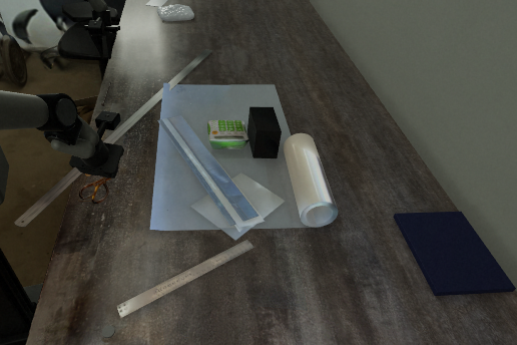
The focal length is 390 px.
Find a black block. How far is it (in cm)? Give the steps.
Position in the image: (263, 131)
Edge pixels: (264, 107), (264, 158)
Span in pixels = 158 - 107 = 51 px
True span ≈ 14.3 cm
Distance = focal length · true span / span in pixels = 390 · 14.3 / 51 = 109.4 cm
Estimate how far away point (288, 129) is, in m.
1.171
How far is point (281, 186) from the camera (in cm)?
98.7
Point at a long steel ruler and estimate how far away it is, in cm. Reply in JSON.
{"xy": [72, 176], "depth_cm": 97.1}
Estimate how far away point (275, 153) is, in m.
1.051
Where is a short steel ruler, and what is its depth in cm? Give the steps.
Position in the image: (231, 255)
Edge pixels: (119, 312), (251, 242)
Span in pixels = √((251 - 119)² + (312 - 242)²) = 149 px
True span ≈ 30.3 cm
Distance = focal length · true span / span in pixels = 390 · 30.3 / 149 = 79.3 cm
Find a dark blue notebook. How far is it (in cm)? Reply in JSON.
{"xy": [451, 243], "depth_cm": 86.0}
